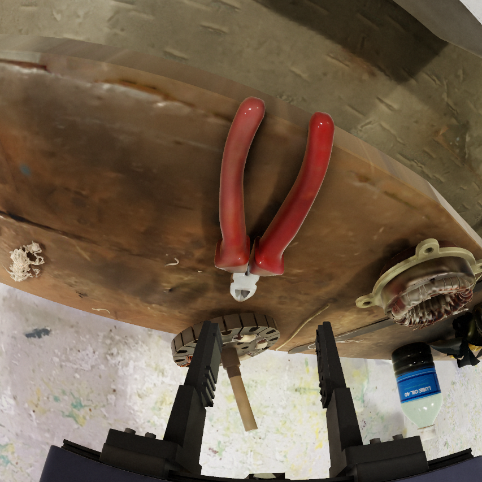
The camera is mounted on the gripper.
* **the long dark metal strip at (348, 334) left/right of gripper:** Right
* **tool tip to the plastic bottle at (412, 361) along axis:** 157 millimetres
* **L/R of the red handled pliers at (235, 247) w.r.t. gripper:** Left
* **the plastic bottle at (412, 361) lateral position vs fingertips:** Right: 239 millimetres
